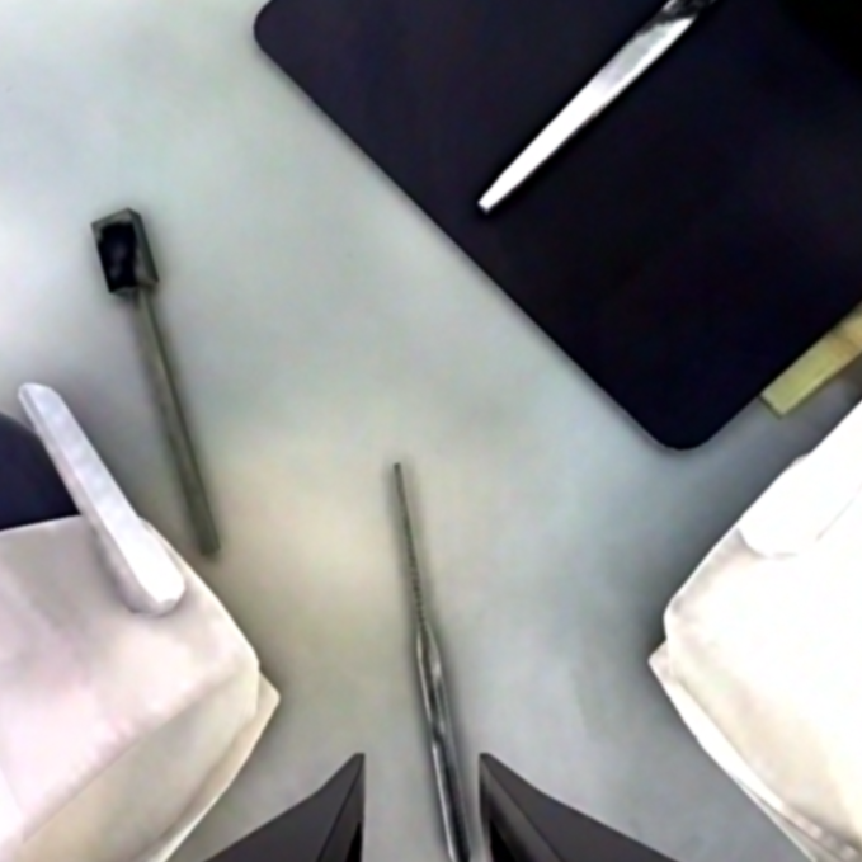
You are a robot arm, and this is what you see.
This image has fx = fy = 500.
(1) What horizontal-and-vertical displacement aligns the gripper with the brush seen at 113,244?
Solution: Left 142 millimeters, up 175 millimeters.
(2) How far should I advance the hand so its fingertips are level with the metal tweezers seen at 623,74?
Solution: 58 millimeters.
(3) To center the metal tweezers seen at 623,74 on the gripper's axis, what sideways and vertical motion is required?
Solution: Right 90 millimeters, up 238 millimeters.
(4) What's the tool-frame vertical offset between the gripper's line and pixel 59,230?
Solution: Up 187 millimeters.
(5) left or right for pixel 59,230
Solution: Left.
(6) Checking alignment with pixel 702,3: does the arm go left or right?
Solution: Right.
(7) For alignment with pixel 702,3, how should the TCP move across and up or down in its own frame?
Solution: Right 123 millimeters, up 267 millimeters.
